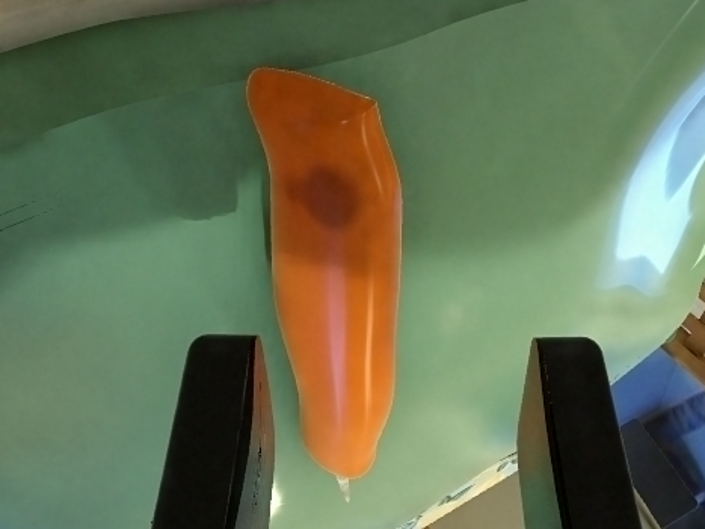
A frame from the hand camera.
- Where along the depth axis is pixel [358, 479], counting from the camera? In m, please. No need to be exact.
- 0.20 metres
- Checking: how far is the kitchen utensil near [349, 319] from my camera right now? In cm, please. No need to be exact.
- 12 centimetres
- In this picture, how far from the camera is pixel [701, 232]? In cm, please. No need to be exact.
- 25 centimetres
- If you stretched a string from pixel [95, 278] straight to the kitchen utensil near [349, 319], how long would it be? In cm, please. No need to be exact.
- 4 centimetres
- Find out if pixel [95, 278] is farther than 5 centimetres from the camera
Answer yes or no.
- yes
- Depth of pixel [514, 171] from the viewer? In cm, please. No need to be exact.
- 15 centimetres
